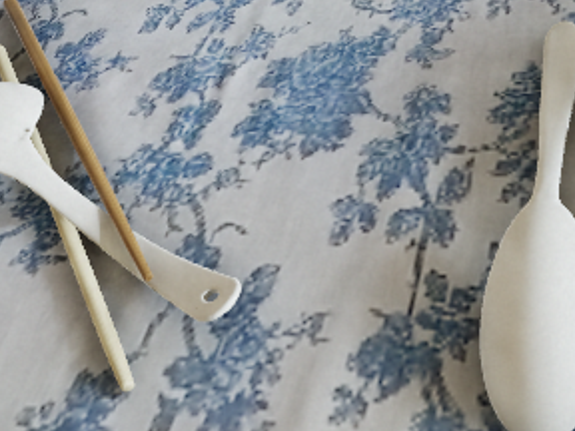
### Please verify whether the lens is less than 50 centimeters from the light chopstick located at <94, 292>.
yes

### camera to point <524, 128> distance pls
I'd say 28.0 centimeters.

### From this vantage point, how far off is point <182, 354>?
That's 26.2 centimeters.

